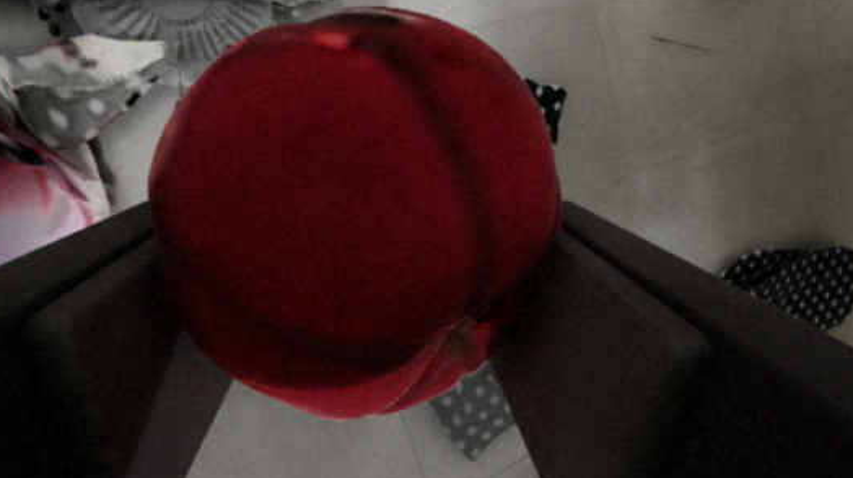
The width across the red pincushion at 342,132 works out to 4 centimetres.
